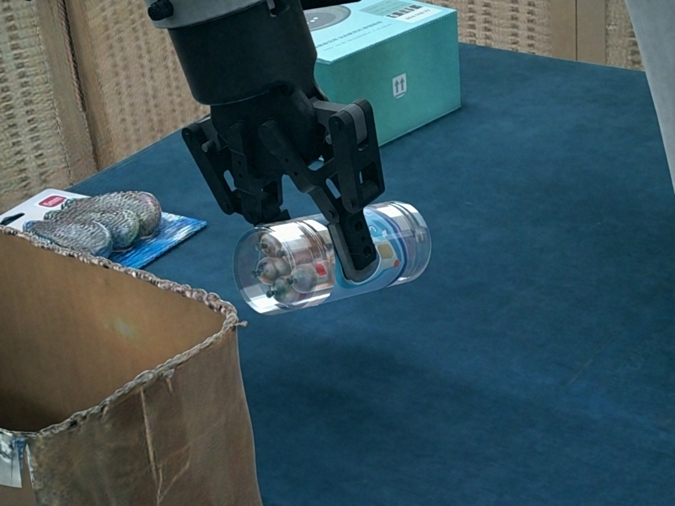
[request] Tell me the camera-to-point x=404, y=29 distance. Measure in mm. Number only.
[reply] 1191
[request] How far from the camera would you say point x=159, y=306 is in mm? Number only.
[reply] 679
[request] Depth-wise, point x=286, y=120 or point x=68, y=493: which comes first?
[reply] point x=68, y=493
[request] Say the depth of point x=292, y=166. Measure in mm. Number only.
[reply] 771
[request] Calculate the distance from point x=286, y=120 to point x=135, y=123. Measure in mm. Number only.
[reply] 997
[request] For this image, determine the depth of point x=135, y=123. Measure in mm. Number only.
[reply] 1731
